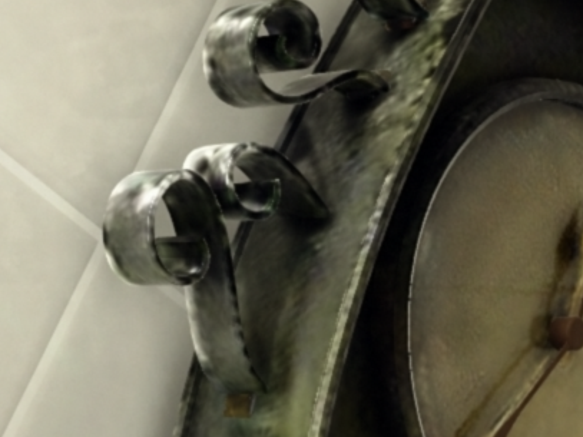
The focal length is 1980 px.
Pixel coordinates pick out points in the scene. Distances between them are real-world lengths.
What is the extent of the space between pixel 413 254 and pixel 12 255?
0.096 m

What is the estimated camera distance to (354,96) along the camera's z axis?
0.497 metres

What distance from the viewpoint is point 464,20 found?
19.16 inches

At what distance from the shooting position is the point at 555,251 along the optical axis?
52.3 centimetres

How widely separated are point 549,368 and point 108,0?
14.7cm

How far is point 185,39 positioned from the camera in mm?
493

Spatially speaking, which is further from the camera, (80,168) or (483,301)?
(483,301)

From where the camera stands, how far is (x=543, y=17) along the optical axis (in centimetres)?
52.7

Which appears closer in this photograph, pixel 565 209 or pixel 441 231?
pixel 441 231

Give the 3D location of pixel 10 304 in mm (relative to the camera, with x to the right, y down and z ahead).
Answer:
(-64, 20, 455)

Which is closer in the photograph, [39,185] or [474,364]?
[39,185]

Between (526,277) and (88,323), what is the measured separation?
0.387 ft

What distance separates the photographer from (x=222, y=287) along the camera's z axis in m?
0.456

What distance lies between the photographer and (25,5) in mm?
459

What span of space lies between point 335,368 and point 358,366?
0.99 inches

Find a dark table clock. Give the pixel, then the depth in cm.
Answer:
(565, 207), 52.6 cm

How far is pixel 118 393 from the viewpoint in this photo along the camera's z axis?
18.75 inches

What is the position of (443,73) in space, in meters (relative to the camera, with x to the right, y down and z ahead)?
(0.037, -0.035, 0.478)
